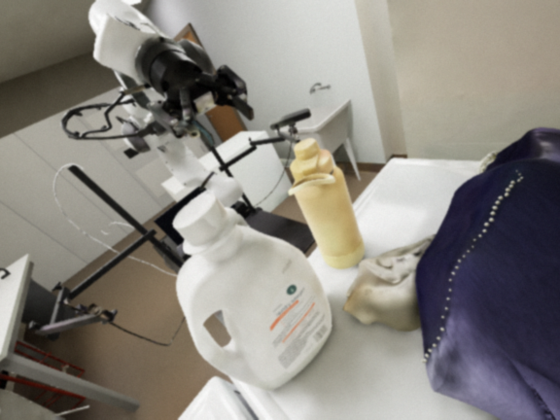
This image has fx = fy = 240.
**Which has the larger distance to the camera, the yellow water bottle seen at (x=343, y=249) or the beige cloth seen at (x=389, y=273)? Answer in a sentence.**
My answer is the yellow water bottle.

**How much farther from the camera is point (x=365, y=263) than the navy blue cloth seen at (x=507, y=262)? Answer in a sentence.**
That's about 18.8 cm.

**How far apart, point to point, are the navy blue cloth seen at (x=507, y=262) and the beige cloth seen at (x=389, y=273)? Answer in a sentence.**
It's about 16.4 cm.

